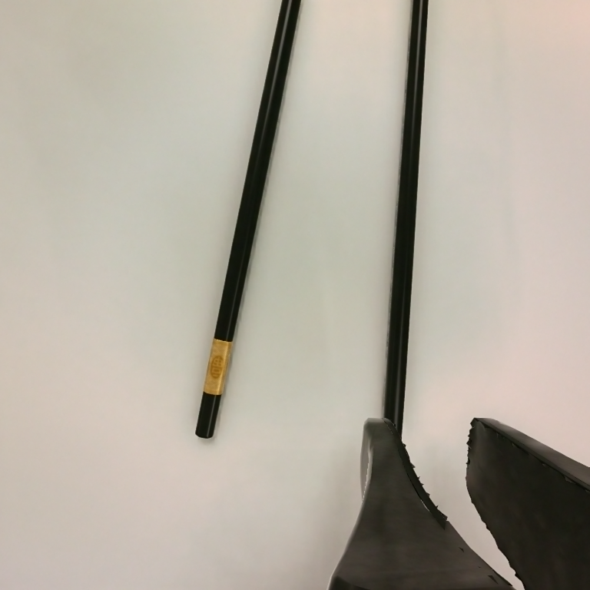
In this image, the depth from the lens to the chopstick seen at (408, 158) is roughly 13 centimetres.
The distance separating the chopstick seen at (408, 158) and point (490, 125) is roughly 3 centimetres.
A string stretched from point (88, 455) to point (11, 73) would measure 13 centimetres.
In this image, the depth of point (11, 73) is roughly 13 centimetres.
